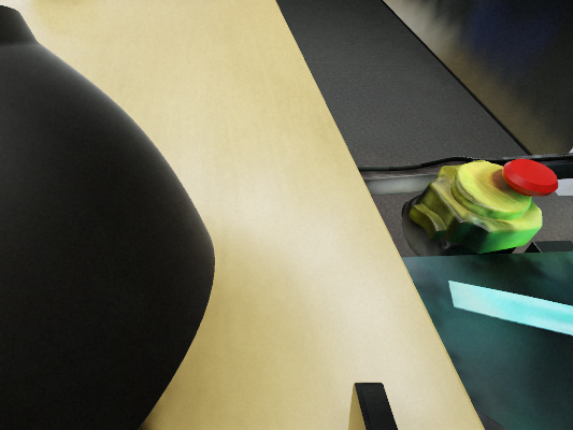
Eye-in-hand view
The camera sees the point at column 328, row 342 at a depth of 14.4 centimeters.
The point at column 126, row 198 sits 7.0 centimeters from the camera.
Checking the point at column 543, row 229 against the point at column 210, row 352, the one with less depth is the point at column 210, row 352.
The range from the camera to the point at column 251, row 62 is 31.3 centimeters.
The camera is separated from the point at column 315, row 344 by 14.3 centimeters.
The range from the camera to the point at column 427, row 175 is 38.8 centimeters.
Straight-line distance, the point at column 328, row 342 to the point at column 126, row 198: 10.0 centimeters.
